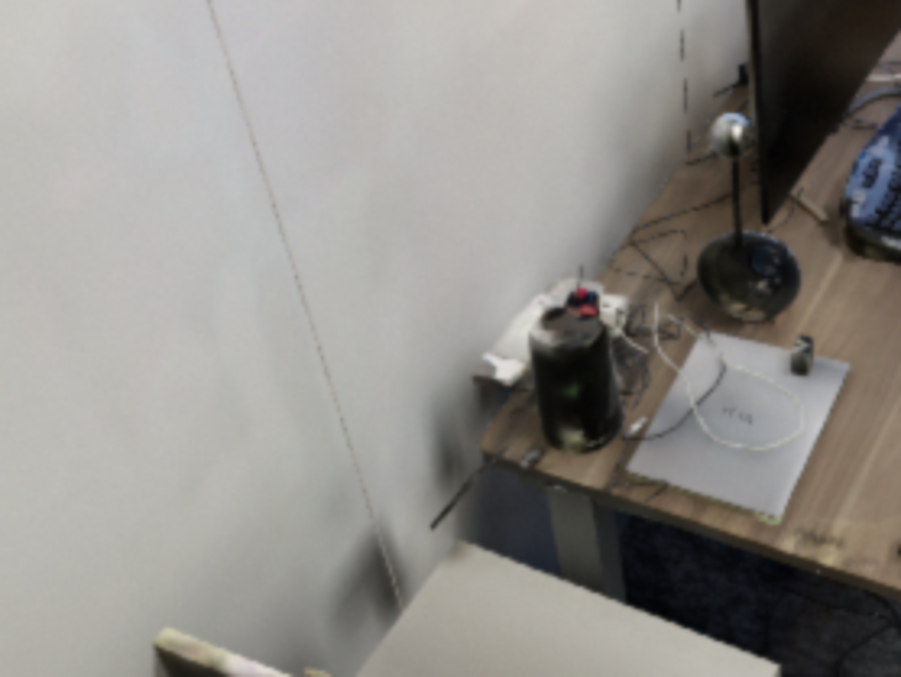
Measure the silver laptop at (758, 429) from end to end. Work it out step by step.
True span: about 21.8 cm
Endpoints: (671, 389), (809, 453)
Span in pixels = sqrt((809 - 671)^2 + (453 - 389)^2) = 152 px
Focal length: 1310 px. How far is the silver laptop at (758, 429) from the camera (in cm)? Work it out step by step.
Depth = focal length * true span / span in pixels = 1310 * 21.8 / 152 = 187.9 cm
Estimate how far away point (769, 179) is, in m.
1.984
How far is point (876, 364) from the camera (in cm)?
188.3
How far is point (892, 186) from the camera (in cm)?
210.8
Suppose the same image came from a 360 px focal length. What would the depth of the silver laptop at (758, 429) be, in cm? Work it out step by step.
Depth = focal length * true span / span in pixels = 360 * 21.8 / 152 = 51.6 cm
